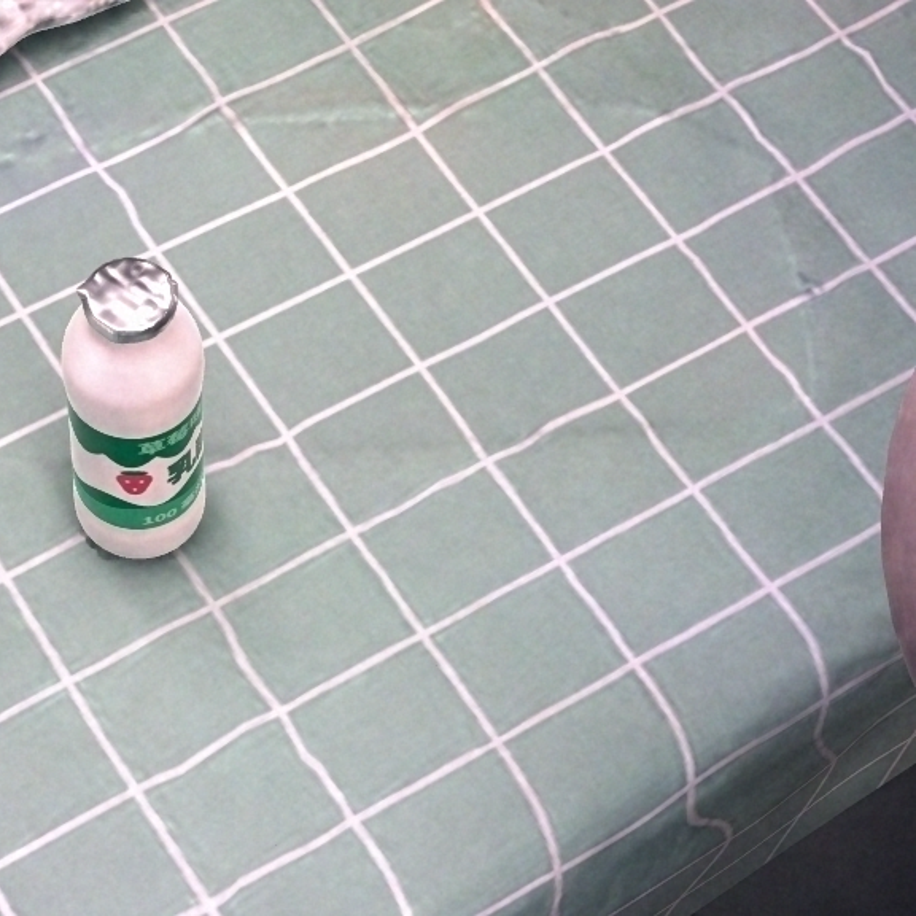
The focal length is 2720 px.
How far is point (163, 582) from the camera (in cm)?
78.1
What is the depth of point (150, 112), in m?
0.866
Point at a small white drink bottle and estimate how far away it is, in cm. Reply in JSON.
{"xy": [128, 431], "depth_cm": 71.8}
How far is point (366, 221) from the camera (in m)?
0.847
